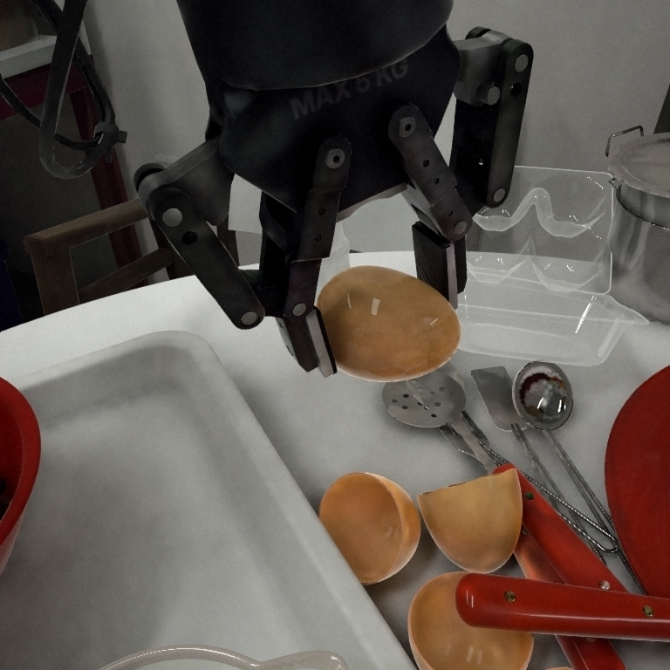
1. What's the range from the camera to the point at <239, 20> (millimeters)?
~149 mm
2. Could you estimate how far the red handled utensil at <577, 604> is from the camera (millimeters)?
~216 mm
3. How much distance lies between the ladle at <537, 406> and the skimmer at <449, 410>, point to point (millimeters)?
~50 mm
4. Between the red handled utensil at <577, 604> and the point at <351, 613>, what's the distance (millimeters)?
~79 mm
